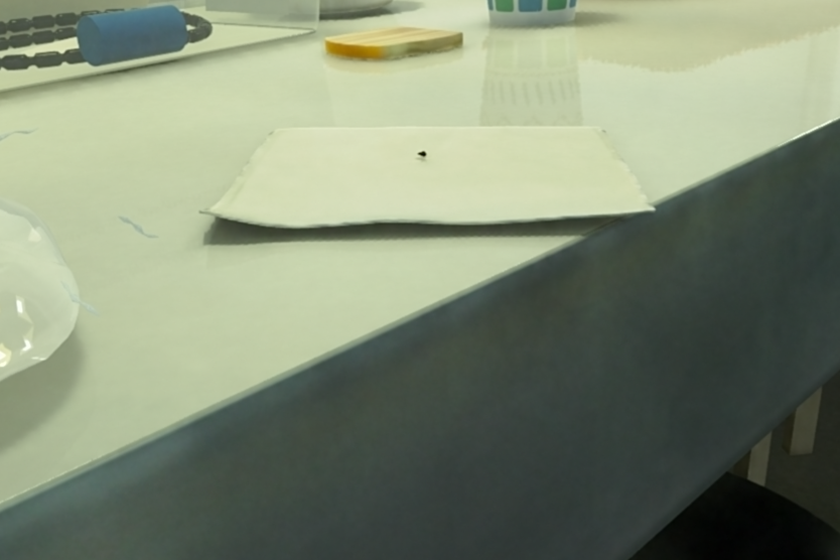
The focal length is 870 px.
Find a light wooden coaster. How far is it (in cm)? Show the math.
Position in the image: (436, 38)
Edges: (326, 50), (463, 35)
Span in pixels = √((463 - 326)² + (50 - 35)²) = 138 px
Physical span ≈ 8.2 cm
Distance from the camera = focal length · physical span / span in pixels = 870 · 8.2 / 138 = 51.7 cm
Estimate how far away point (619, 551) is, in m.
0.28
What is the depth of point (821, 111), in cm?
32.7
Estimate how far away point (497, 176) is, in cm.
26.6
